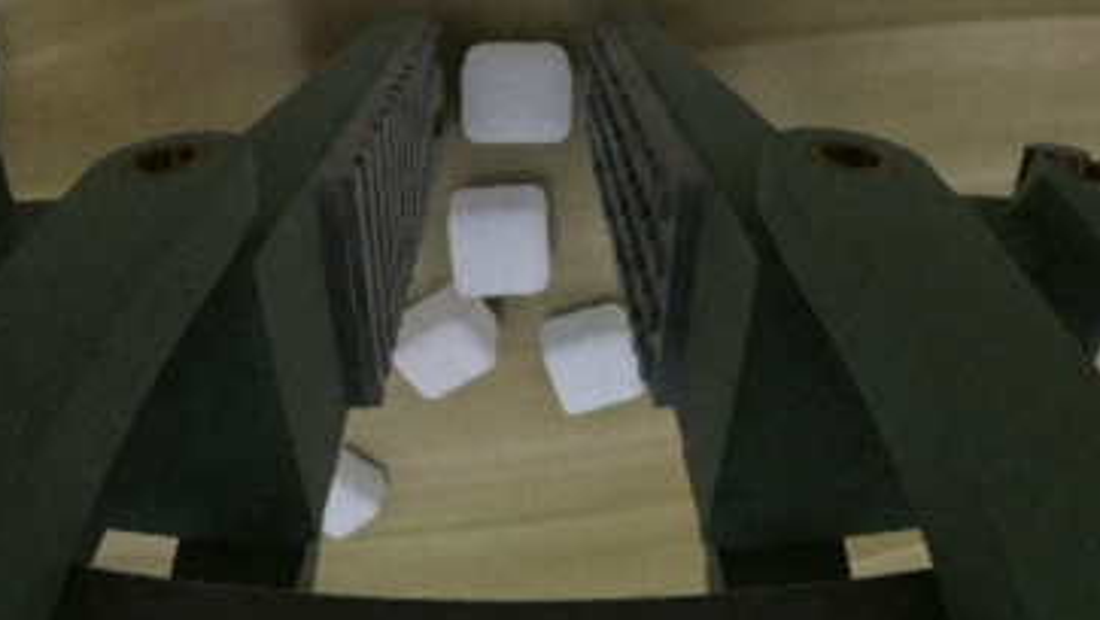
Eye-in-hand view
Operator: For my lab report, what is the width of the white sugar cube seen at (521, 95) in m?
Robot: Roughly 0.016 meters
Operator: How wide does the hand have to open to take the sugar cube seen at (493, 250) in m?
Robot: Roughly 0.016 meters
Operator: If you stretched a string from the sugar cube seen at (493, 250) straight to the white sugar cube seen at (521, 95), how long would it be in m?
Robot: Roughly 0.027 meters
